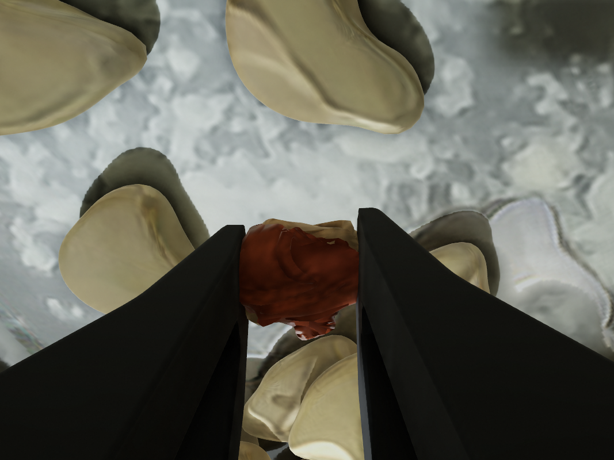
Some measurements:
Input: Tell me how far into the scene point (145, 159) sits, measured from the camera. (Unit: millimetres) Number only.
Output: 204
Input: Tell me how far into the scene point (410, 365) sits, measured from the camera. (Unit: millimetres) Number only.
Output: 64
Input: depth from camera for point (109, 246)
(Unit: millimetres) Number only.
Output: 202
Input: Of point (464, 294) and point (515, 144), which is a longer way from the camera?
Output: point (515, 144)
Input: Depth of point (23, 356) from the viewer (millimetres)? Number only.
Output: 245
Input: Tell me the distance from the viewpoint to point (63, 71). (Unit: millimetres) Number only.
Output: 177
